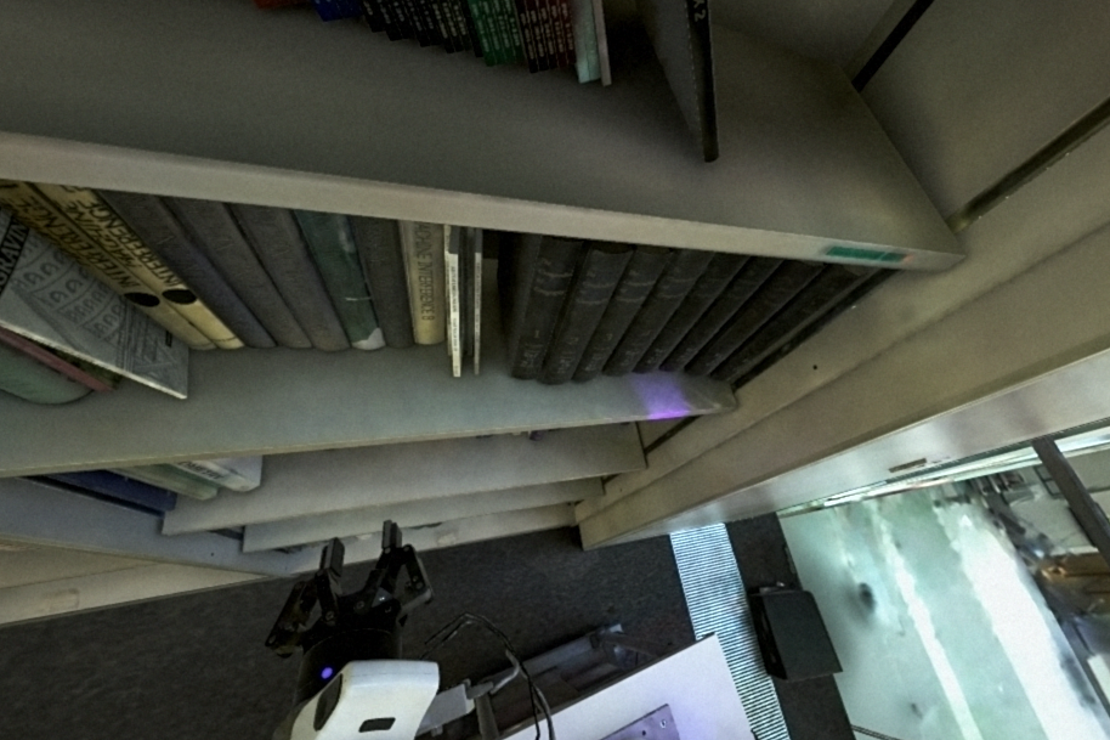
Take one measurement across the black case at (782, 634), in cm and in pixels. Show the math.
True size ≈ 29.5 cm
Edge pixels: (758, 641), (824, 623)
Size in pixels = √((824 − 758)² + (641 − 623)²) = 68 px
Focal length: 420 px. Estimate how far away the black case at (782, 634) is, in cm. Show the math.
Distance = focal length × true size / size in pixels = 420 × 29.5 / 68 = 182.2 cm
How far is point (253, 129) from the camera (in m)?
0.207
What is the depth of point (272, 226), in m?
0.371
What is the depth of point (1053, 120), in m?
0.353
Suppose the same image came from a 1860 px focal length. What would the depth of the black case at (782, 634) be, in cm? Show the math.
Distance = focal length × true size / size in pixels = 1860 × 29.5 / 68 = 806.9 cm
